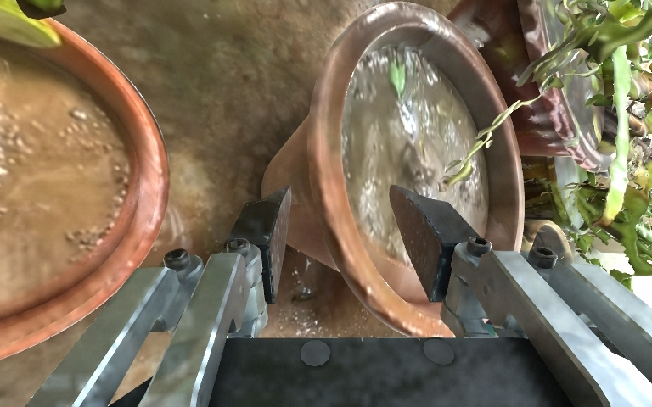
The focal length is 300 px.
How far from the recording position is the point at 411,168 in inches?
9.78

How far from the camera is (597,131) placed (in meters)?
0.419

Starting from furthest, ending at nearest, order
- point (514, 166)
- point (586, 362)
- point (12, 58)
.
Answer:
point (514, 166) → point (12, 58) → point (586, 362)

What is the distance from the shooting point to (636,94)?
28.5 centimetres

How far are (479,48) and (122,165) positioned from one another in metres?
0.385

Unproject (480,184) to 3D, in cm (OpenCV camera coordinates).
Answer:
(16.6, -2.1, 32.0)

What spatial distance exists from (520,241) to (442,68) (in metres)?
0.192

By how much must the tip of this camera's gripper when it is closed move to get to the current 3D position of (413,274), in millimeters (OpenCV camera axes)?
(66, 64, 108)

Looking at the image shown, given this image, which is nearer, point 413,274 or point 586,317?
point 586,317

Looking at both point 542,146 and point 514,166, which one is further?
point 542,146

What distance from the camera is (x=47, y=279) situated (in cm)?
17.8

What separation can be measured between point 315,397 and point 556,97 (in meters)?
0.360

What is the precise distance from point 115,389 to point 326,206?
5.18 inches

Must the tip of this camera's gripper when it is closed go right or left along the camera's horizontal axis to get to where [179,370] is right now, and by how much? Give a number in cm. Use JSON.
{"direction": "left", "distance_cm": 2.5}

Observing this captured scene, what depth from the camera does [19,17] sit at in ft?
0.534

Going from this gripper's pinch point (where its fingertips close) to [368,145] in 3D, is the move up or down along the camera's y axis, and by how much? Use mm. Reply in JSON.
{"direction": "up", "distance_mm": 38}

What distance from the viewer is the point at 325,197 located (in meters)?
0.166

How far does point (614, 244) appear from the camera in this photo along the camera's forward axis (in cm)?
110.5

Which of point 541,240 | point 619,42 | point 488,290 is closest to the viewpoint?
point 488,290

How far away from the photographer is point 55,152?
0.605 feet

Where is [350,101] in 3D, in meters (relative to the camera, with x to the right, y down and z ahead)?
(0.018, -0.076, 0.219)

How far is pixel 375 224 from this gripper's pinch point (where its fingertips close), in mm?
95

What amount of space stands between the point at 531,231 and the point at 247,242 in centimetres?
46.8

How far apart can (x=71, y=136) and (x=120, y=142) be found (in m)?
0.026

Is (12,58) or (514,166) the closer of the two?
(12,58)

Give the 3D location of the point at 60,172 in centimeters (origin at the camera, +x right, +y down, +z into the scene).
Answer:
(-16.6, -1.9, 18.5)

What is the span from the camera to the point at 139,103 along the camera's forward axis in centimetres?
19.0
